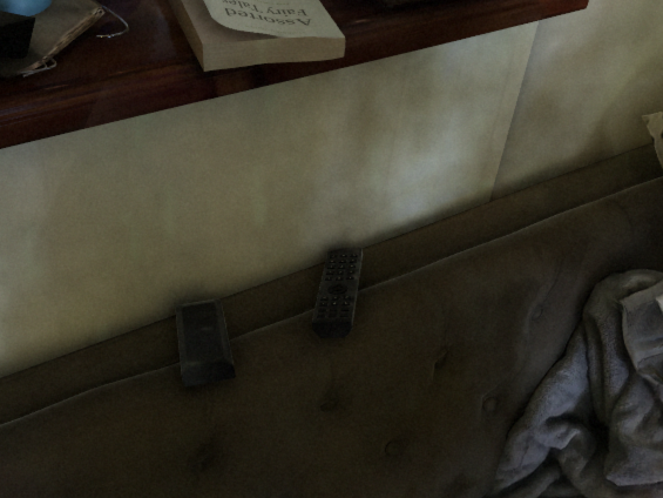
The black remote near (335, 316) and the light grey towel near (633, 450): distance? Answer in a sentence. The direct distance between the black remote near (335, 316) and the light grey towel near (633, 450) works out to 46.1 centimetres.
what depth is the black remote near (335, 316) at
Answer in a sentence. Seen from the camera, the black remote near (335, 316) lies at a depth of 101.9 centimetres.
how far the point at (319, 189) from the point at (316, 422)
Answer in a sentence. Between the point at (319, 189) and the point at (316, 422), the distance is 26.9 centimetres.
